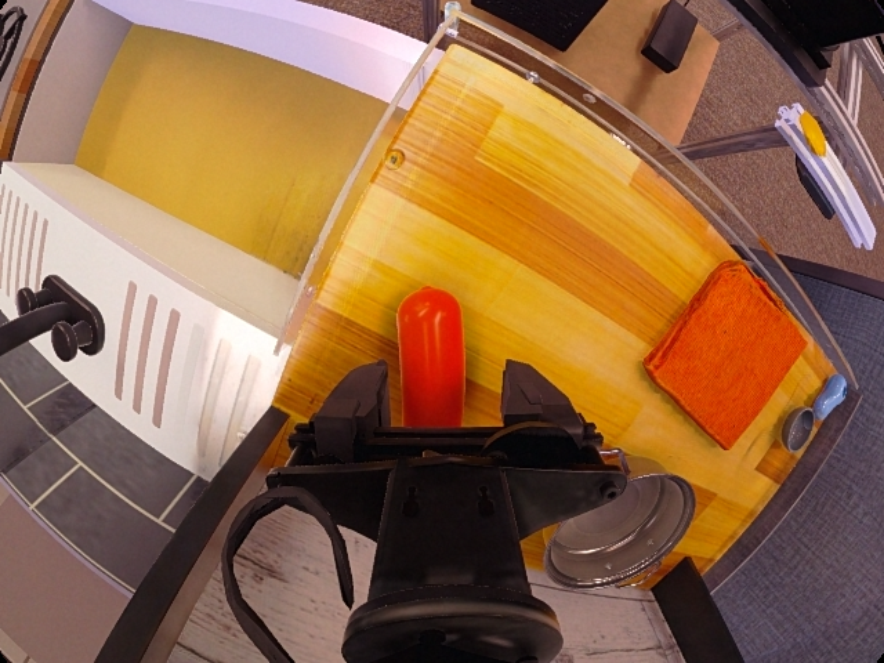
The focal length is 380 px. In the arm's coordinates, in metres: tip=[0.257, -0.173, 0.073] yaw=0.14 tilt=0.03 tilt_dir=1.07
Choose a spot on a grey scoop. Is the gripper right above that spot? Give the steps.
Grey scoop: at (801, 417)
Going straight down, the gripper lands at: (445, 369)
Error right in the image ~ 0.278 m
Error up in the image ~ -0.051 m
Image right, in the arm's axes = (cos(yaw), sin(yaw)) = (cos(0.14), sin(0.14)) = (0.990, 0.140)
Image up, in the arm's axes = (-sin(yaw), cos(yaw)) = (-0.140, 0.990)
Move = error right * image right + error up * image up = 0.278 * (0.990, 0.140) + (-0.051) * (-0.140, 0.990) = (0.282, -0.012) m
Target = tip + move = (0.257, -0.173) + (0.282, -0.012) = (0.539, -0.185) m
Distance to move = sqrt(0.282**2 + (-0.012)**2) = 0.282 m
Lined up (within 0.02 m)? 0.282 >= 0.02, so no
